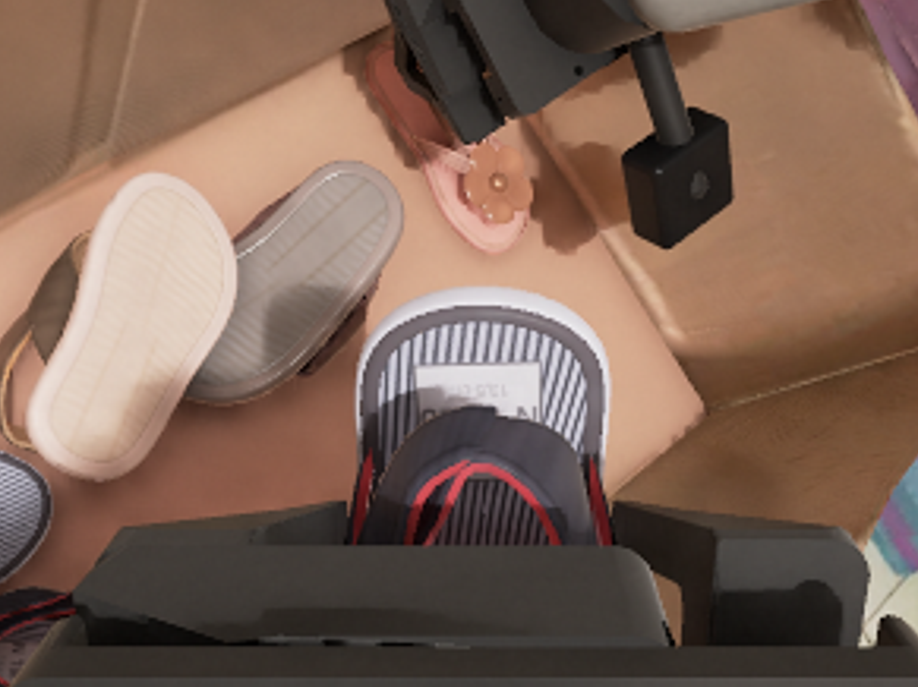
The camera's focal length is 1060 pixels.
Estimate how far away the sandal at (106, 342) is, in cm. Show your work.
True size ≈ 13.1 cm
Edge pixels: (40, 453), (198, 190)
Size in pixels = sqrt((198 - 40)^2 + (453 - 190)^2) = 307 px
Distance = focal length * true size / size in pixels = 1060 * 13.1 / 307 = 45.2 cm
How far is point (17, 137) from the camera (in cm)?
40.7
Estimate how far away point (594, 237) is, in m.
0.61
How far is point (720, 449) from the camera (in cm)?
54.9
